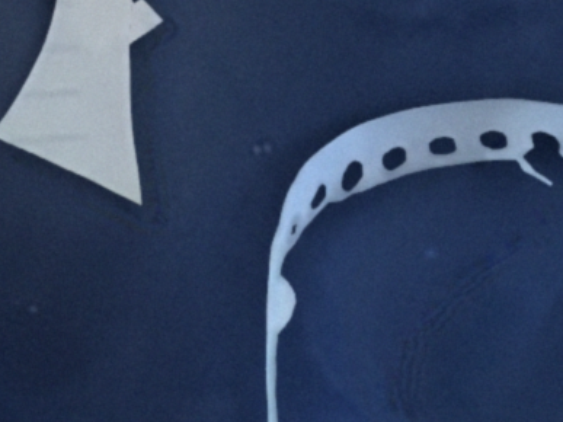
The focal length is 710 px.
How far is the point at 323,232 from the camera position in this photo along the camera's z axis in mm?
140

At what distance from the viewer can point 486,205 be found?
142 mm

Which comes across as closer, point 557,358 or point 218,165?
point 218,165

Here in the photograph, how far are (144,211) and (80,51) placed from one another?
0.032m

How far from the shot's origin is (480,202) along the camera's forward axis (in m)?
0.142

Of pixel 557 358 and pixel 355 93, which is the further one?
pixel 557 358

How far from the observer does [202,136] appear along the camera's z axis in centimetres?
13.3

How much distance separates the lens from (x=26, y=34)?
0.124m

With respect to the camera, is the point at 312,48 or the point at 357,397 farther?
the point at 357,397

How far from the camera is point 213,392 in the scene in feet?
0.490

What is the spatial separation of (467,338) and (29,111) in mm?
98

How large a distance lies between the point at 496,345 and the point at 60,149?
9.7cm

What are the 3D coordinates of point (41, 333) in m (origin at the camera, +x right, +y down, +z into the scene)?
(-0.049, 0.025, 0.141)

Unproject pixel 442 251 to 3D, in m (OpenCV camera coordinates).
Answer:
(0.032, 0.008, 0.144)

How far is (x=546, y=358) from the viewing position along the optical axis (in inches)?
6.09

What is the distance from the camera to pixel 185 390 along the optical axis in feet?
0.487

